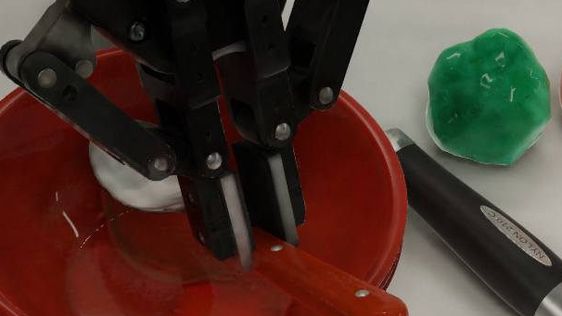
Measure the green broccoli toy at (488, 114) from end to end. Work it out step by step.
True size ≈ 5.7 cm
Edges: (488, 29), (488, 164)
Size in pixels = 164 - 29 = 135 px
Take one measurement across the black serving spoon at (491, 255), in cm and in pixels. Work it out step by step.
True size ≈ 2.7 cm
Edges: (476, 274), (519, 224)
Size in pixels = √((519 - 476)² + (274 - 224)²) = 66 px
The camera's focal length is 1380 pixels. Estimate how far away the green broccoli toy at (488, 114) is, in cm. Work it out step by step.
Distance = focal length × true size / size in pixels = 1380 × 5.7 / 135 = 58.3 cm
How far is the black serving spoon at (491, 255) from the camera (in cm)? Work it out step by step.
Distance = focal length × true size / size in pixels = 1380 × 2.7 / 66 = 56.5 cm
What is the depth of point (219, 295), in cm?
52.6
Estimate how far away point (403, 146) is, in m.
0.563
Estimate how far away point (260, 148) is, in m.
0.452
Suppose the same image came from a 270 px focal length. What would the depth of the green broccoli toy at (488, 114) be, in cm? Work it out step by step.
Distance = focal length × true size / size in pixels = 270 × 5.7 / 135 = 11.4 cm
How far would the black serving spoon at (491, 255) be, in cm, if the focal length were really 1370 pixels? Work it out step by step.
Distance = focal length × true size / size in pixels = 1370 × 2.7 / 66 = 56.0 cm
